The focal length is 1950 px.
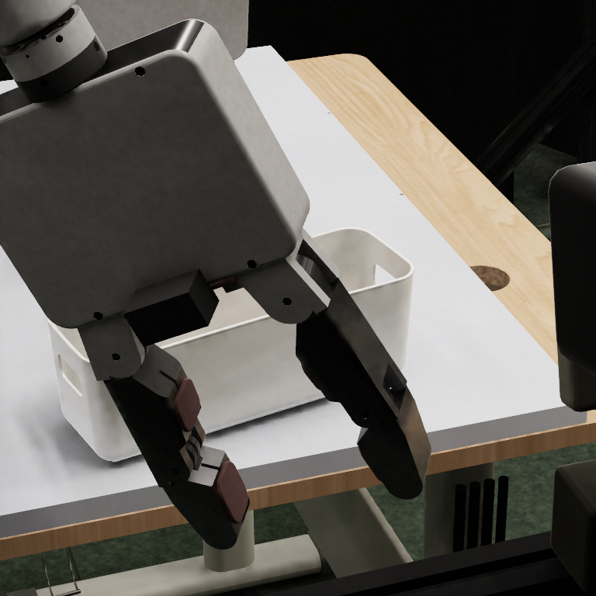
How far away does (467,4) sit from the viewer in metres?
3.083

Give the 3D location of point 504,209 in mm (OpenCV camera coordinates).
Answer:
(196, -84, 1847)

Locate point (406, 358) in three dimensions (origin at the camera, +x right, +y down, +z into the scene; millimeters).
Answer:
(85, 48, 1527)

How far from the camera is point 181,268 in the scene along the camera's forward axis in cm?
101.6

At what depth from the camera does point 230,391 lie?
1.446m

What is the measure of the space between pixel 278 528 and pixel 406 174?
76.1 centimetres

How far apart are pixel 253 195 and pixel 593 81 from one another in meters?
2.137

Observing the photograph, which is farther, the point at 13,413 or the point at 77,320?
the point at 13,413

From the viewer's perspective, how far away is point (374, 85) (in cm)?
212.3

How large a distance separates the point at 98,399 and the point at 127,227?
40.4cm

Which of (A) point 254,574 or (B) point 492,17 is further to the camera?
(B) point 492,17

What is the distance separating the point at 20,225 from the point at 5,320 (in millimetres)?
619

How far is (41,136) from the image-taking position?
989 mm

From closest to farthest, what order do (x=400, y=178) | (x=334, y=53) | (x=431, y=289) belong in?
1. (x=431, y=289)
2. (x=400, y=178)
3. (x=334, y=53)

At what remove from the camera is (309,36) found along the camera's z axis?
121.09 inches

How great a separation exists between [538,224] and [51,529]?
2.022m

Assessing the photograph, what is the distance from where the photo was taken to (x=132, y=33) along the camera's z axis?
5.178ft

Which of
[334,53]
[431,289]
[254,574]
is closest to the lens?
[431,289]

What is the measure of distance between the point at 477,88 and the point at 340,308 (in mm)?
2174

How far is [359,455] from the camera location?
4.783 ft

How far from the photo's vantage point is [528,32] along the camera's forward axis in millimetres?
3461

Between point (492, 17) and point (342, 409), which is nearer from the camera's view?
point (342, 409)

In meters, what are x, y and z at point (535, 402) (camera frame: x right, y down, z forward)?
(0.183, 0.081, 1.505)
